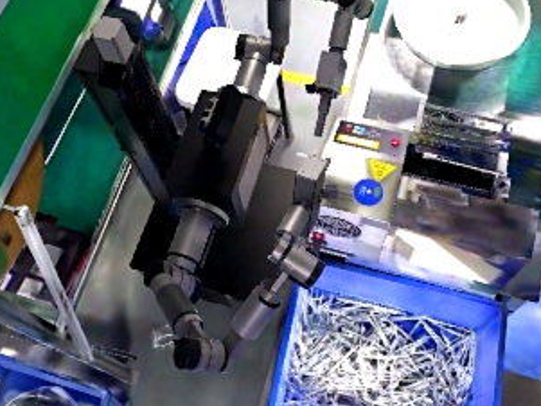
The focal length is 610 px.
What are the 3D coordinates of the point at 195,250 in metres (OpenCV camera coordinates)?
(-0.188, 0.117, 1.536)

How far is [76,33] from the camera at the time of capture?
1444 millimetres

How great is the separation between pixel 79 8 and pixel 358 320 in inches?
44.76

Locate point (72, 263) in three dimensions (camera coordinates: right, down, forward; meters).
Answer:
(-0.519, 0.156, 1.613)

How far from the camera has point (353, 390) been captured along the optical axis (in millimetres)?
1689

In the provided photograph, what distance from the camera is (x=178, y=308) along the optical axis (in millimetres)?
1332

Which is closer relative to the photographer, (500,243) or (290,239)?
(290,239)

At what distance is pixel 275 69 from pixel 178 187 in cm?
67.0

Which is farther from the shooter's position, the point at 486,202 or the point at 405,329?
the point at 405,329

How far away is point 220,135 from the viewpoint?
4.610 feet

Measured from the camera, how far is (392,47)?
1.903m

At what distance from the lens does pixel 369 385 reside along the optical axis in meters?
1.697

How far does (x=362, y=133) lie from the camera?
1.493 m

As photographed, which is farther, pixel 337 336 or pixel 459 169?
pixel 337 336

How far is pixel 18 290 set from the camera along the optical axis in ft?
5.149

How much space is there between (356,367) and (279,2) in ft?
3.347

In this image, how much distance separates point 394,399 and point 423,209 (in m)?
0.598
